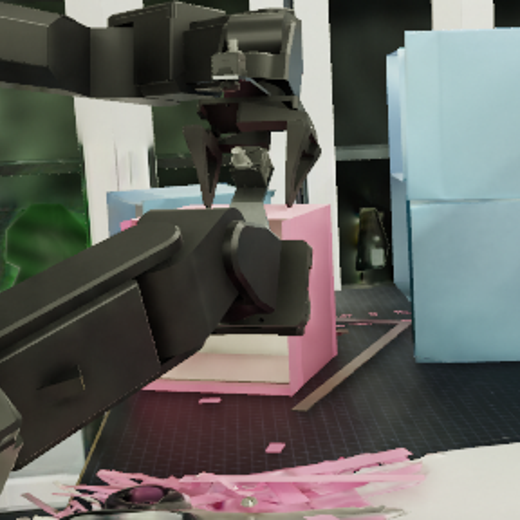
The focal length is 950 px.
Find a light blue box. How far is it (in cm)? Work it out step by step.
Position in the image: (457, 134)
Edges: (485, 28), (487, 198)
Apparent span = sqrt((487 - 485)^2 + (198 - 28)^2) = 170 px
Real span ≈ 15.6 cm
Depth = focal length * real span / apparent span = 950 * 15.6 / 170 = 87.2 cm
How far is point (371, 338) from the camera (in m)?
1.032
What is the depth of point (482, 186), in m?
0.895
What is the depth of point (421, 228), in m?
0.897
